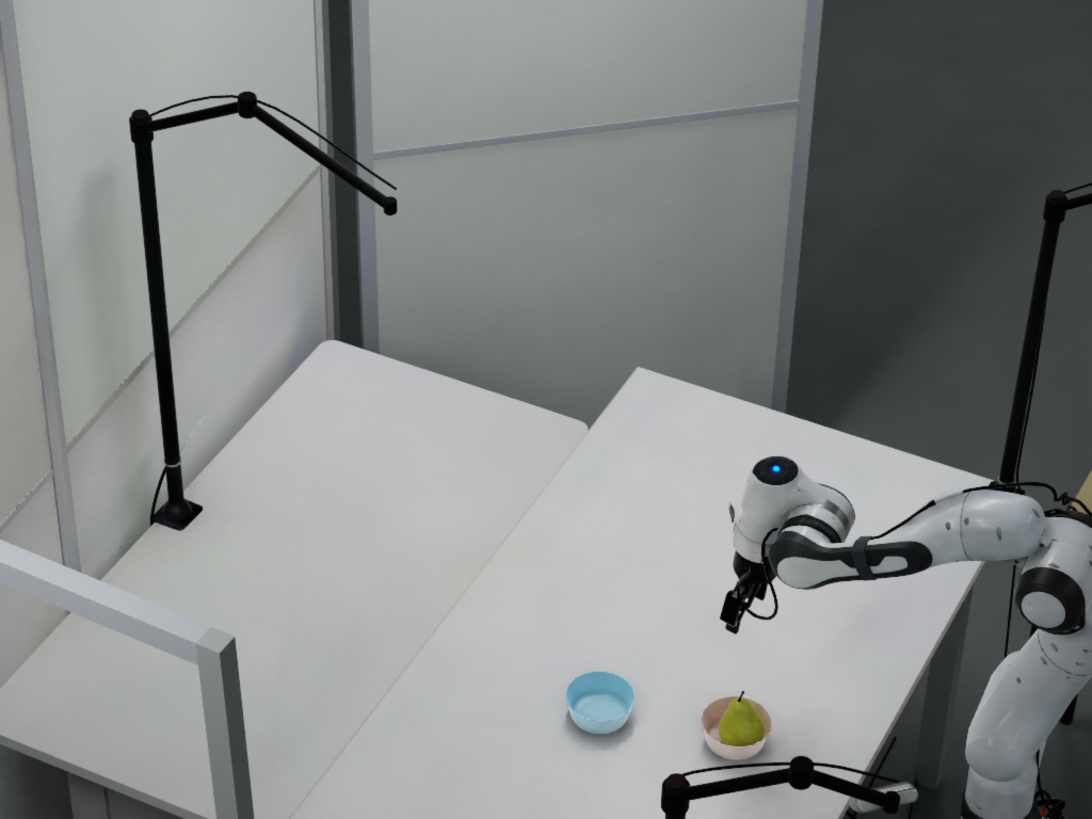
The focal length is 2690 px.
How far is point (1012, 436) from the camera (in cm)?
493.0
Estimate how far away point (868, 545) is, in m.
4.117
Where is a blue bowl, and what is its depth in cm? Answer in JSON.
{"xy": [591, 702], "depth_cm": 461.6}
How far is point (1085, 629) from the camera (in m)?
4.084
